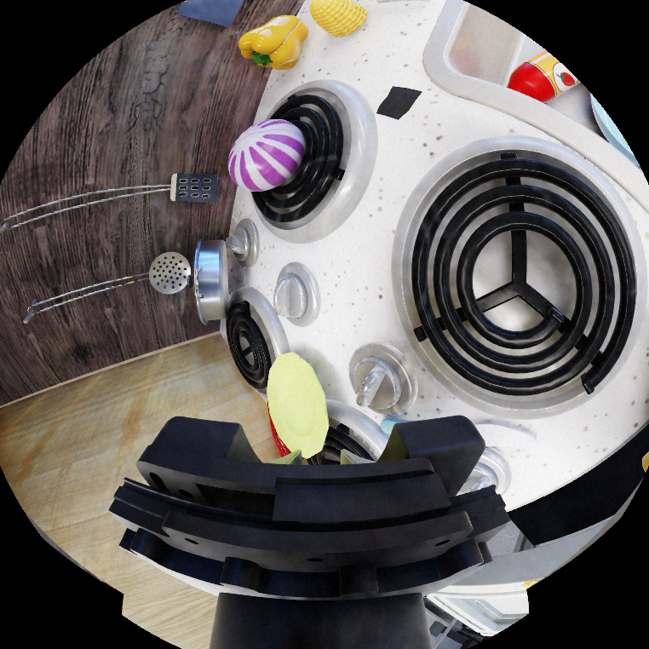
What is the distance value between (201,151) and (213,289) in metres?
0.144

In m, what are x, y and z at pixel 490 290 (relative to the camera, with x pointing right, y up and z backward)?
(0.077, 0.016, -0.094)

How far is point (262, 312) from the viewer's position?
23.2 centimetres

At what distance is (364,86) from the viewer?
10.3 centimetres

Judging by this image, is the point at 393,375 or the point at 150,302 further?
the point at 150,302

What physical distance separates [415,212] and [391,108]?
72 millimetres

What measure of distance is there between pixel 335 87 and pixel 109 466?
1.336 ft

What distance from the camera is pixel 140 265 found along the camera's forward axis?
213mm

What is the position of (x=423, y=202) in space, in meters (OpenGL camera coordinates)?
(0.048, 0.059, -0.100)

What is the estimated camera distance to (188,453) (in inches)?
1.47

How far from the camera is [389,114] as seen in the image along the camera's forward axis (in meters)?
0.101

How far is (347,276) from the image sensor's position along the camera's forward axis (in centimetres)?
16.0

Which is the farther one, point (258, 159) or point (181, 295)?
point (181, 295)

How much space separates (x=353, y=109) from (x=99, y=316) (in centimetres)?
32.5

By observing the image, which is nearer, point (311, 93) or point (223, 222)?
point (311, 93)

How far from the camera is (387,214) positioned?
127 mm

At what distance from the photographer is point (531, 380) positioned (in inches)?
2.97
